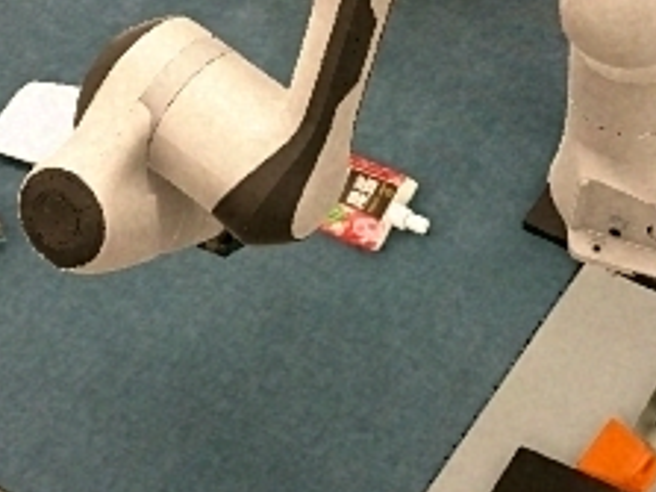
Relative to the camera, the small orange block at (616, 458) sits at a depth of 6.9 ft.
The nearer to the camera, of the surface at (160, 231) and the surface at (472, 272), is the surface at (160, 231).
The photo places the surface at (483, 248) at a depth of 5.4 ft.
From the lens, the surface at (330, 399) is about 5.1 ft away.
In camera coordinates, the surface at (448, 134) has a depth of 5.6 ft.
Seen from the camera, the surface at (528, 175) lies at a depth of 5.5 ft.
